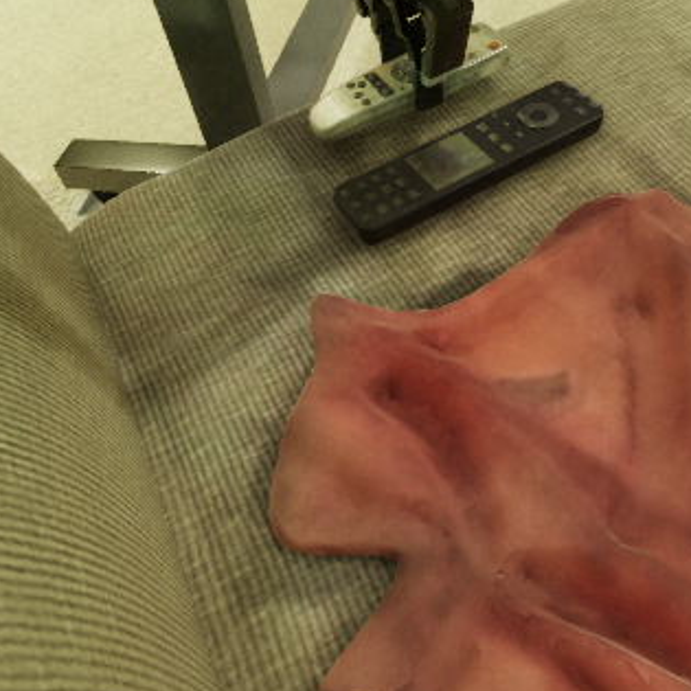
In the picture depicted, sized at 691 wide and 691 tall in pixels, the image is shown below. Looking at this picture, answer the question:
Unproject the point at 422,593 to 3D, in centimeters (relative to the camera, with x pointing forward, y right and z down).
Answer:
(33.8, 3.6, 11.3)

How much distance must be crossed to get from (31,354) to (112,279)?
18.3 cm

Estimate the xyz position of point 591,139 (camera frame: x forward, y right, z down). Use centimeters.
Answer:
(50.2, 17.7, -14.8)

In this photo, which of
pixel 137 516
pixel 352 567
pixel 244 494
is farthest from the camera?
pixel 244 494

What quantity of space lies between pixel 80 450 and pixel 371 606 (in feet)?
0.498

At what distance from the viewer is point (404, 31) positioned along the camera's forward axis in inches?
18.46

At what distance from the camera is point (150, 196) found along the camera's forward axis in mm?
538

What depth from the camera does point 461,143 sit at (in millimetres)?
494

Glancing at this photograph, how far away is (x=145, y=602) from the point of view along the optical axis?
0.939 feet

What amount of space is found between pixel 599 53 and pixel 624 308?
0.264m

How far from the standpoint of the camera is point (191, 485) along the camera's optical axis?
39.5 centimetres

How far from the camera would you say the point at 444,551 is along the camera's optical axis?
344mm

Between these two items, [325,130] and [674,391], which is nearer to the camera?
[674,391]

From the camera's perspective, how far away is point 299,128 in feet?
1.838

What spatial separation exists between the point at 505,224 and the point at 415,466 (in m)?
0.191

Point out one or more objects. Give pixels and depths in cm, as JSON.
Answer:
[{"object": "long black remote control", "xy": [505, 128], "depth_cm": 49.7}]

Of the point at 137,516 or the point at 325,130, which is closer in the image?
the point at 137,516

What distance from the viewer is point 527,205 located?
47.5 centimetres
